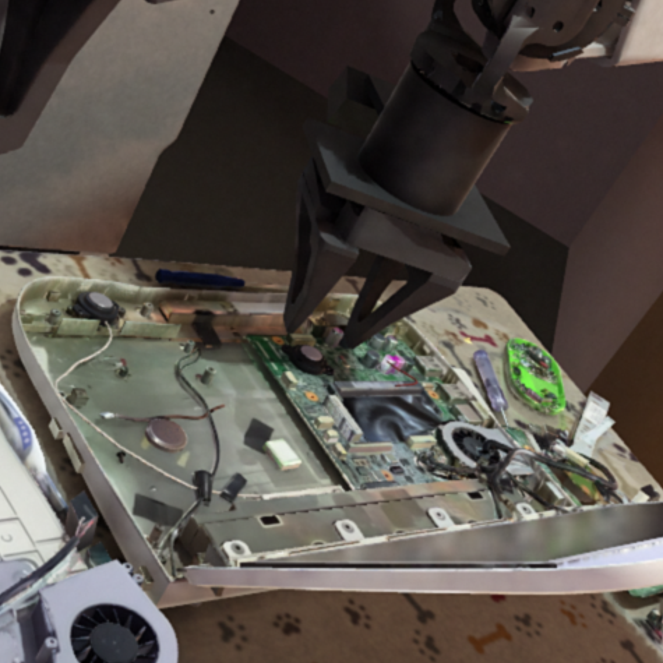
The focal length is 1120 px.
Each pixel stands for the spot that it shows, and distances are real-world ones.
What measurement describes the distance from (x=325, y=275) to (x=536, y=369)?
261mm

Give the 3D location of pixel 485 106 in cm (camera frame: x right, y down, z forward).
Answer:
(6.8, -10.0, 49.8)

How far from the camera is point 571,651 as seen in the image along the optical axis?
547mm

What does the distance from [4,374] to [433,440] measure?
0.751 feet

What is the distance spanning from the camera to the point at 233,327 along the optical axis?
2.036 feet

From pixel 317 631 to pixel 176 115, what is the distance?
1.919 feet

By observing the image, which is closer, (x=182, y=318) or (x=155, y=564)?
(x=155, y=564)

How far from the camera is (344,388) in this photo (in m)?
0.606

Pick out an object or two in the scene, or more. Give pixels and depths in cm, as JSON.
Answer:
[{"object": "small white block", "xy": [282, 452], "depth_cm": 54.9}, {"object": "green tray", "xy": [533, 381], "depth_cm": 75.1}, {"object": "round black speaker", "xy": [298, 355], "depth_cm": 61.2}, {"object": "grey laptop fan", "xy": [106, 648], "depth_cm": 38.5}, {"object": "screwdriver", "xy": [214, 281], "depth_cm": 65.2}]

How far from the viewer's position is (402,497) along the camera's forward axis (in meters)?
0.545

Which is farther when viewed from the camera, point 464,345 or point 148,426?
point 464,345

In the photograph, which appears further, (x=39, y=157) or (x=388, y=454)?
(x=39, y=157)

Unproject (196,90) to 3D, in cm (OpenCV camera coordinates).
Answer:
(-11.5, -20.4, 94.8)

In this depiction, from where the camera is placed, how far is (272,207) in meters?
2.505

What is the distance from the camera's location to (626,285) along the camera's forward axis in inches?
89.14

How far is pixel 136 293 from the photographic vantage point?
1.932 ft

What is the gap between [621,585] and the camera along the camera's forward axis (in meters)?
0.294

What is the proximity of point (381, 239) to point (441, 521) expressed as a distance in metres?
0.139
